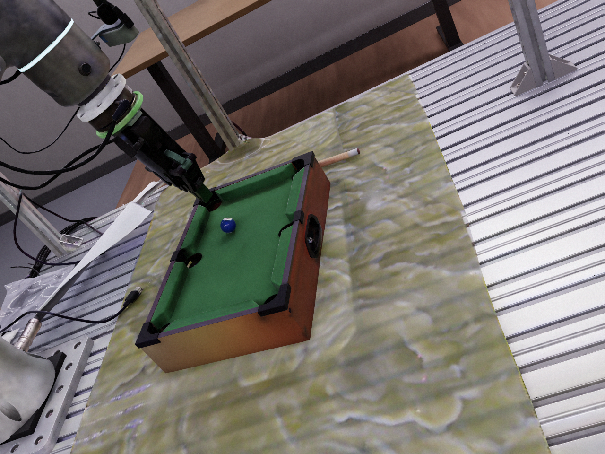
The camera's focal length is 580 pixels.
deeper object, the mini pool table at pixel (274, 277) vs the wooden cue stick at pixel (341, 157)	wooden cue stick
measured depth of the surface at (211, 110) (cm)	123.0
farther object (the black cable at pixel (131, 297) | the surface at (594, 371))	black cable at pixel (131, 297)
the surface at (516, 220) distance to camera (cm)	73.2
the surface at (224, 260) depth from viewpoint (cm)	88.5
